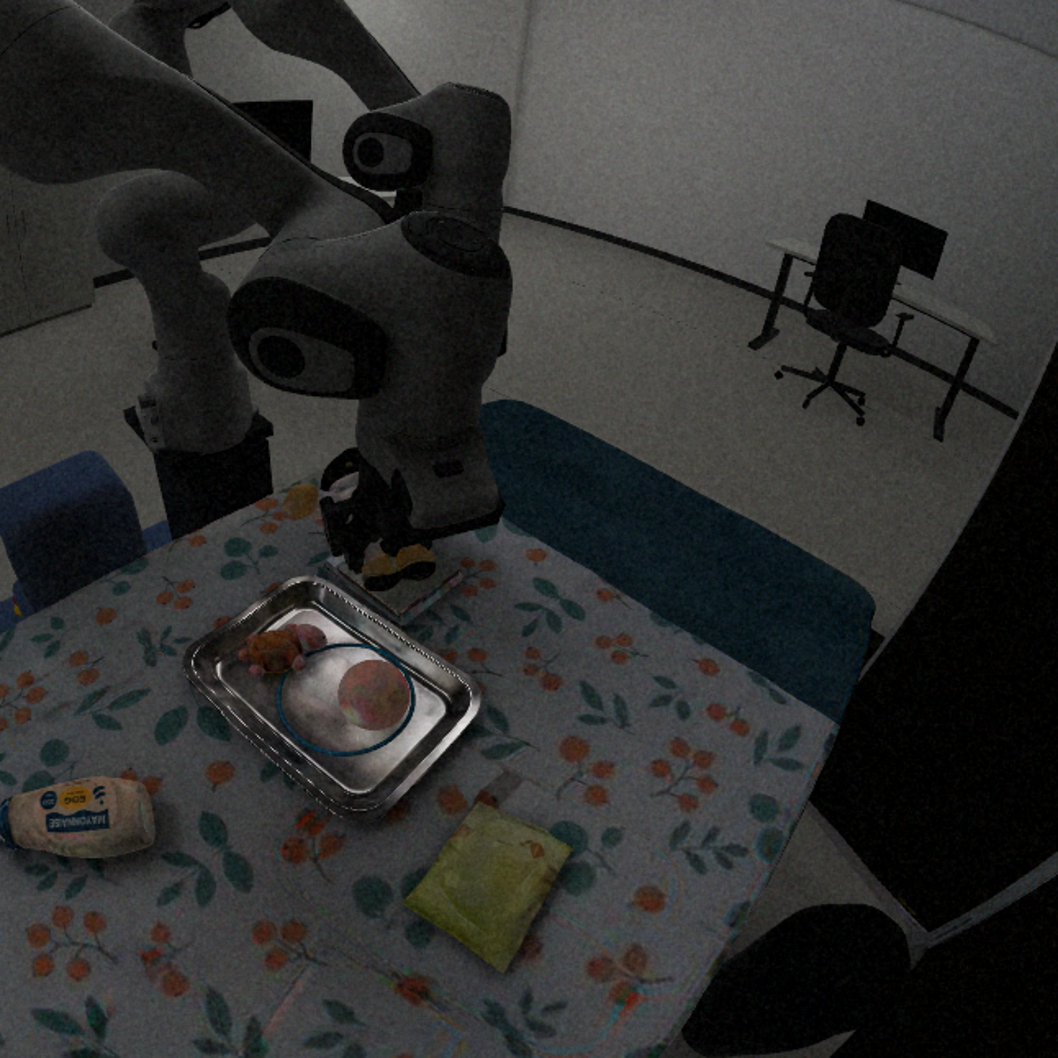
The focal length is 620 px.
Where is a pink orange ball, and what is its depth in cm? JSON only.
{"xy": [372, 698], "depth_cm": 48.6}
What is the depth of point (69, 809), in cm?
36.6
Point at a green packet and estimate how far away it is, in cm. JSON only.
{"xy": [508, 872], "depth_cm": 40.8}
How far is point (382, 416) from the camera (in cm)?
40.9
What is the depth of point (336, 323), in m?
0.342
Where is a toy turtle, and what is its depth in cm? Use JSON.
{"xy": [310, 637], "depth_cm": 55.9}
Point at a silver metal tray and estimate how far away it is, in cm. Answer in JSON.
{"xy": [370, 790], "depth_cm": 47.3}
